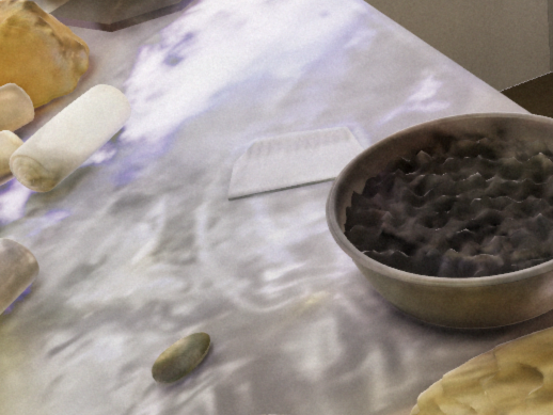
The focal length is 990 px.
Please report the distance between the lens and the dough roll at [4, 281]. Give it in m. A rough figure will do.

0.98

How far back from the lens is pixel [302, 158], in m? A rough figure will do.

1.12

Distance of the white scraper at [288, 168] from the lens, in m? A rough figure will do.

1.11

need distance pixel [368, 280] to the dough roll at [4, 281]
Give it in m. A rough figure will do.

0.37

